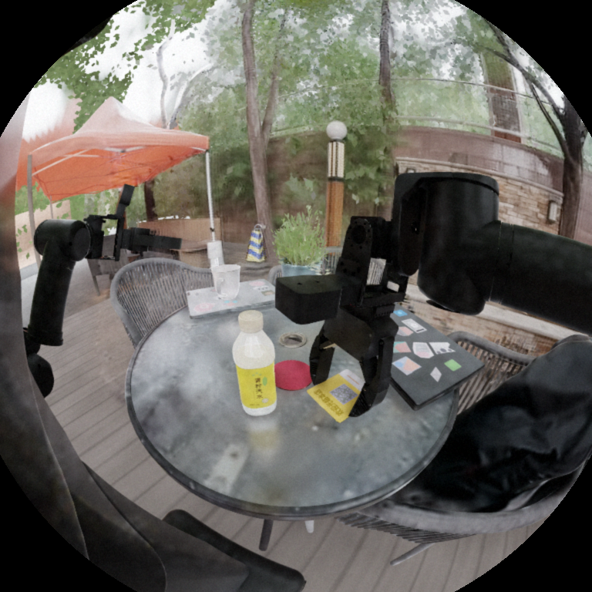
The scene depth at the bottle near (254, 364) is 28.1 cm.
Relative to the camera, the green plant near (287, 237) sits at a depth of 74.0 cm.
The distance from the camera to the chair near (130, 330) is 60.9 cm.
